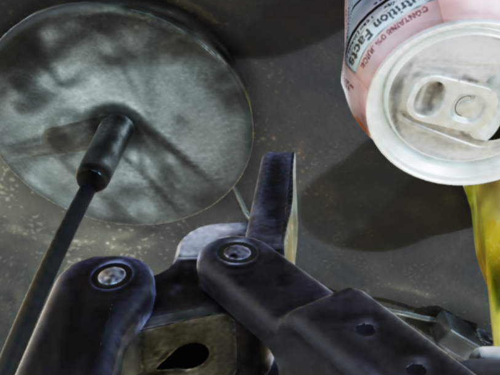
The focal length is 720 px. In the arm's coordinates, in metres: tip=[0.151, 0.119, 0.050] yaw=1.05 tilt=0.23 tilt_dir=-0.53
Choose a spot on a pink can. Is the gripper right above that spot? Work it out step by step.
Pink can: pixel (495, 8)
Spot straight below the gripper: (466, 99)
Gap right in the image ≈ 0.004 m
Gap up in the image ≈ 0.025 m
Image right, in the arm's axes = (cos(yaw), sin(yaw)) = (cos(1.05), sin(1.05)) = (0.498, 0.867)
Image up, in the arm's axes = (-sin(yaw), cos(yaw)) = (-0.867, 0.498)
Move = gap right × image right + gap up × image up = 0.004 × (0.498, 0.867) + 0.025 × (-0.867, 0.498) = (-0.020, 0.016) m
New position = tip + move = (0.151, 0.119) + (-0.020, 0.016) = (0.131, 0.135) m
Distance to move = √((-0.020)² + 0.016²) = 0.026 m
Lined up (within 0.02 m)? 0.026 ≥ 0.02, so no
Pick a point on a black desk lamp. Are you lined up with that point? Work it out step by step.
Black desk lamp: pixel (65, 126)
Spot straight below the gripper: (466, 99)
Gap right in the image ≈ -0.156 m
Gap up in the image ≈ -0.085 m
Image right, in the arm's axes = (cos(yaw), sin(yaw)) = (cos(1.05), sin(1.05)) = (0.498, 0.867)
Image up, in the arm's axes = (-sin(yaw), cos(yaw)) = (-0.867, 0.498)
Move = gap right × image right + gap up × image up = -0.156 × (0.498, 0.867) + (-0.085) × (-0.867, 0.498) = (-0.004, -0.178) m
New position = tip + move = (0.151, 0.119) + (-0.004, -0.178) = (0.147, -0.059) m
Distance to move = √((-0.004)² + (-0.178)²) = 0.178 m
Lined up (within 0.02 m)? 0.178 ≥ 0.02, so no
